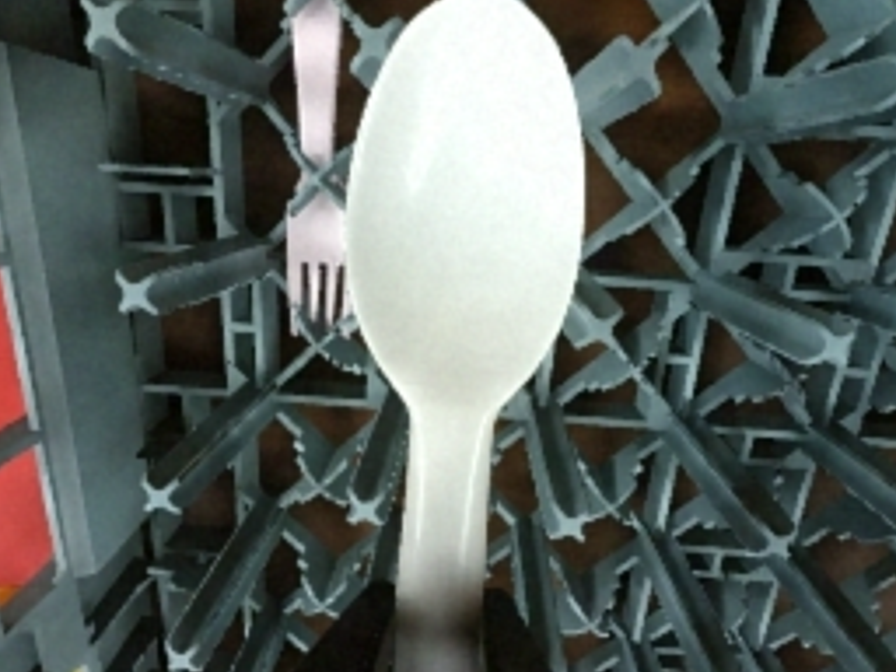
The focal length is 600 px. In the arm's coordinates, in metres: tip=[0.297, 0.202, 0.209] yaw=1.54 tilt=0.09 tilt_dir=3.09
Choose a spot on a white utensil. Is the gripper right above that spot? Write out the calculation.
White utensil: at (316, 127)
Spot straight below the gripper: (461, 356)
Error right in the image ≈ -0.048 m
Error up in the image ≈ 0.077 m
Image right, in the arm's axes = (cos(yaw), sin(yaw)) = (cos(1.54), sin(1.54)) = (0.031, 1.000)
Image up, in the arm's axes = (-sin(yaw), cos(yaw)) = (-1.000, 0.031)
Move = error right * image right + error up * image up = -0.048 * (0.031, 1.000) + 0.077 * (-1.000, 0.031) = (-0.078, -0.046) m
New position = tip + move = (0.297, 0.202) + (-0.078, -0.046) = (0.219, 0.156) m
Distance to move = sqrt((-0.078)^2 + (-0.046)^2) = 0.091 m
Lined up (within 0.02 m)? 0.091 >= 0.02, so no
